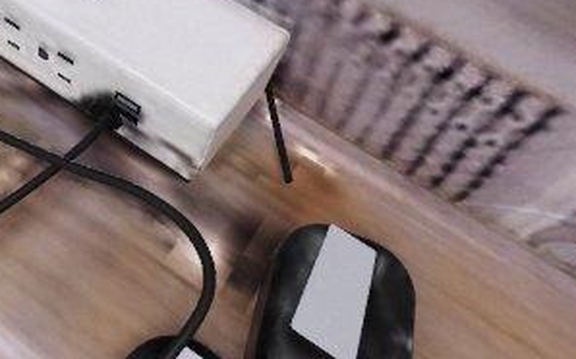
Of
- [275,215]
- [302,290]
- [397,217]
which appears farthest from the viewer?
[397,217]

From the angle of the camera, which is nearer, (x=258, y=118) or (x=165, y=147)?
(x=165, y=147)

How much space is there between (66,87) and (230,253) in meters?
0.10

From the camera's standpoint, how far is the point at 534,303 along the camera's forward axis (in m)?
0.28

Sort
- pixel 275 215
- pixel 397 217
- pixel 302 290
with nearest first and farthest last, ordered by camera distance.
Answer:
1. pixel 302 290
2. pixel 275 215
3. pixel 397 217

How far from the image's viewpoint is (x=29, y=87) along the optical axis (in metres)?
0.24

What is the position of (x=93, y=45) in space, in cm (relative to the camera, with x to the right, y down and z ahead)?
(-7.8, -5.4, 21.0)

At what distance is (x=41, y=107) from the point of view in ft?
0.79

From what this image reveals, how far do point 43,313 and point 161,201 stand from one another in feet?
0.21

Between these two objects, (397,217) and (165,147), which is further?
(397,217)

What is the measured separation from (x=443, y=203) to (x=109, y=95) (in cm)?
16.9

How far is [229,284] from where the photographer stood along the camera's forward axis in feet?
0.76

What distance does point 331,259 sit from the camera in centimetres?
22.1

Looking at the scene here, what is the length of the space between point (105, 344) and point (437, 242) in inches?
6.22

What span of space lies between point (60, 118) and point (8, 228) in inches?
2.32

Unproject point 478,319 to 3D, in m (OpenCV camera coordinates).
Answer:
(0.078, 0.058, 0.266)

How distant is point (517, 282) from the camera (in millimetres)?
284

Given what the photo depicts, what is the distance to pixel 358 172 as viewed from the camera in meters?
0.29

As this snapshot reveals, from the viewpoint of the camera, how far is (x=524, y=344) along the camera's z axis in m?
0.27

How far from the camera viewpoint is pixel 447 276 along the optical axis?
27.2cm

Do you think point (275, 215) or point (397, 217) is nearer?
point (275, 215)

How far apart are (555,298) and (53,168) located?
230 mm

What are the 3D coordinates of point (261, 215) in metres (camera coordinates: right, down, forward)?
(-0.013, 0.015, 0.254)
